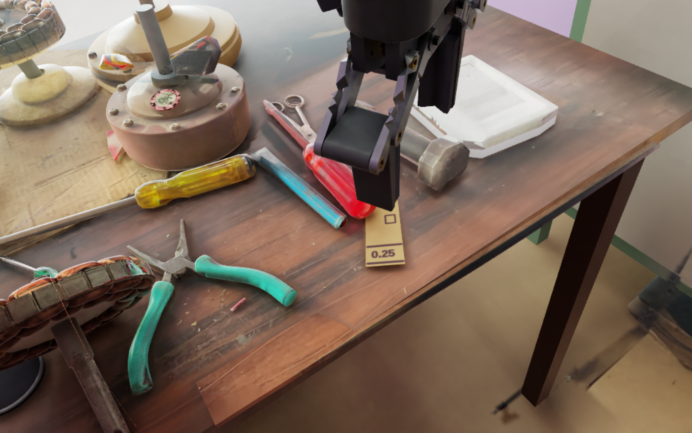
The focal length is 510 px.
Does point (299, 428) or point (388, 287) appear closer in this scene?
point (388, 287)

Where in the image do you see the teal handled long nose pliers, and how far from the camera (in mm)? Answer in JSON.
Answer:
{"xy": [209, 266], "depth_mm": 417}

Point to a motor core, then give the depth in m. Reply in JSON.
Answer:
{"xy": [28, 311], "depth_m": 0.284}

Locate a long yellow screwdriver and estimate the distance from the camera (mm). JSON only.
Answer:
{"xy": [215, 176], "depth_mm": 493}

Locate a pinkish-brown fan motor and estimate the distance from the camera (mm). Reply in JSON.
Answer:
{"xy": [199, 123], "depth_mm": 492}

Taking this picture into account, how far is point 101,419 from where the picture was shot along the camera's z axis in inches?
13.00

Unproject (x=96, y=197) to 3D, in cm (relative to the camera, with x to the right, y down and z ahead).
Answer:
(-25.3, -1.9, 51.4)

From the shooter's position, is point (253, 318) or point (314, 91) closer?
point (253, 318)

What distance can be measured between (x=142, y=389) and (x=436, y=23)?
1.006 ft

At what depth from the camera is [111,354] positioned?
387mm

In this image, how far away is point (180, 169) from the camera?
0.523 m

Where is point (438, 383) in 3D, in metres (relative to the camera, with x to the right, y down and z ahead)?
(0.207, 0.373, 1.134)

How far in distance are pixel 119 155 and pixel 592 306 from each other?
111.8 cm

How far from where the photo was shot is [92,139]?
23.17 inches

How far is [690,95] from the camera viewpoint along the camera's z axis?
53.2 cm

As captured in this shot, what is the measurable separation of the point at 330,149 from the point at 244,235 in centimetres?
24.8

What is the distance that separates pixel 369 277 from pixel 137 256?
0.206 metres

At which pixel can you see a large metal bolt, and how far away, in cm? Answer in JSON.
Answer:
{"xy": [433, 154], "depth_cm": 44.3}

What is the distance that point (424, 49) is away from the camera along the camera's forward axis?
0.760 ft

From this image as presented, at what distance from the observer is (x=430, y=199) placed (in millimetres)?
466

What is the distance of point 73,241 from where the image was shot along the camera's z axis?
0.478m

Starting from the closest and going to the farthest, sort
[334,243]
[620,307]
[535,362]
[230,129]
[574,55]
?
[334,243] < [230,129] < [574,55] < [535,362] < [620,307]
